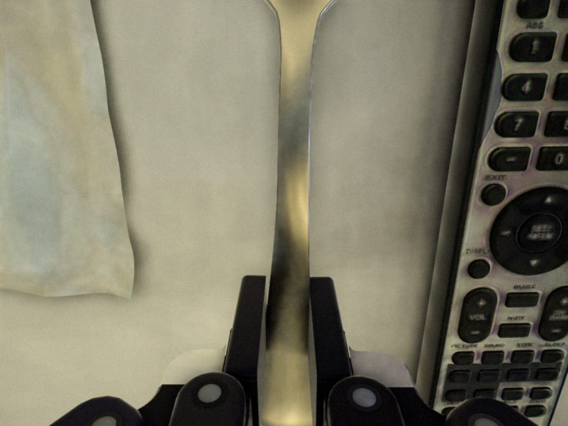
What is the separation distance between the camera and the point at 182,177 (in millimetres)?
137

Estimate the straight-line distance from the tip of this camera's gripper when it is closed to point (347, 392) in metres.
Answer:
0.047

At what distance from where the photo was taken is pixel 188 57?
0.401ft

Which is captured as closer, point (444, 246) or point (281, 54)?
point (281, 54)

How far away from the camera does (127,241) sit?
14.3 cm

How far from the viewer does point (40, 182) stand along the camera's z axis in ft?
0.426

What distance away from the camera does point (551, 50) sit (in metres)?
0.102

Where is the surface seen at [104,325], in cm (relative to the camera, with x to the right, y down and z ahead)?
(-7.3, 4.6, 16.2)

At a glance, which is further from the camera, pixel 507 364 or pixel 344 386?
pixel 507 364

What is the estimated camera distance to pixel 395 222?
0.477ft

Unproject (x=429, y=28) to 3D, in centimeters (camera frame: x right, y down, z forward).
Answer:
(4.4, -5.6, 12.0)

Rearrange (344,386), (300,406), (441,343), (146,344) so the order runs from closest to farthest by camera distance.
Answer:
(344,386) < (300,406) < (441,343) < (146,344)

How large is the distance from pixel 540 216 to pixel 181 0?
0.408ft

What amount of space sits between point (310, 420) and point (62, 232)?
0.338ft

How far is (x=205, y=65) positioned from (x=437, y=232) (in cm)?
10.0

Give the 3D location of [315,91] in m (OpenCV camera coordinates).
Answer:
(0.010, -0.039, 0.127)

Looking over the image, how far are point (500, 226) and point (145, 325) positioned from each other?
0.135m

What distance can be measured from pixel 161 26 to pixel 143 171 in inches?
1.84

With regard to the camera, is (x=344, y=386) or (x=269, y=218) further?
(x=269, y=218)

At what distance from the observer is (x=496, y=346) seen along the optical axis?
139 millimetres

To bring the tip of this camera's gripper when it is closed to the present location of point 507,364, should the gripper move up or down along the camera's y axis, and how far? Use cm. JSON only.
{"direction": "down", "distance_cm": 2.7}

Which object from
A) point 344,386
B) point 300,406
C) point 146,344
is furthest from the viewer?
point 146,344

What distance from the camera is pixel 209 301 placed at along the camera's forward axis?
158 millimetres

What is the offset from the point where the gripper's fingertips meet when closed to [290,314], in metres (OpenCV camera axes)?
(0.001, 0.000, -0.008)

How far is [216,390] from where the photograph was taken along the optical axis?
68mm

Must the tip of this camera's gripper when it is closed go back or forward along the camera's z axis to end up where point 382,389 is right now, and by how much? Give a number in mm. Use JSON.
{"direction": "back", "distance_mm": 45}

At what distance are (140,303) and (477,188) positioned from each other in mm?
128
